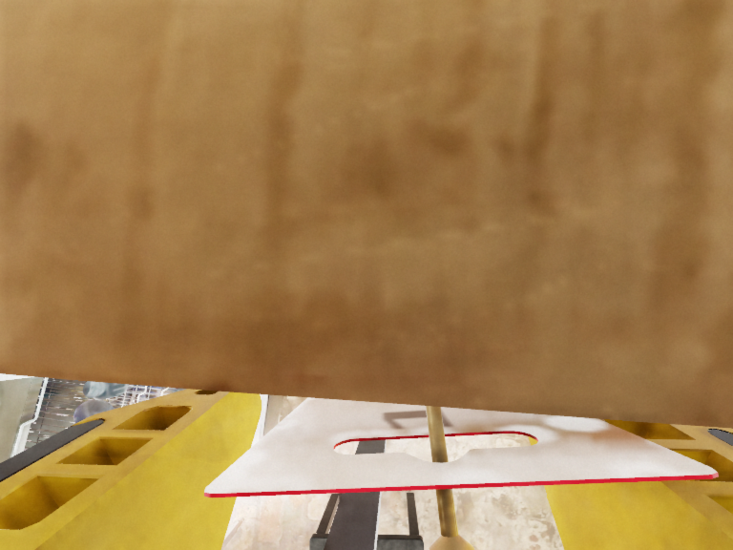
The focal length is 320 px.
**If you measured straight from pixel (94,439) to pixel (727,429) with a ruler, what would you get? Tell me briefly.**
The distance separating pixel (94,439) and pixel (727,429) is roughly 120 millimetres.

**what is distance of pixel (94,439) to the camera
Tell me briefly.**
Pixel (94,439) appears at a camera distance of 62 millimetres.

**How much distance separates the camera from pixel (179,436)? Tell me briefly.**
The distance between the lens and pixel (179,436) is 64 millimetres.

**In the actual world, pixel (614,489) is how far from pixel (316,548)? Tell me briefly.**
The real-world distance between pixel (614,489) and pixel (316,548) is approximately 1508 millimetres.

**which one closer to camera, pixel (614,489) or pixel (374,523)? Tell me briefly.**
In the comparison between pixel (614,489) and pixel (374,523), the closer to the camera is pixel (614,489).

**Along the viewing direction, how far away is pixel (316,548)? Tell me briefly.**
From where the picture was taken, pixel (316,548) is about 1191 millimetres away.

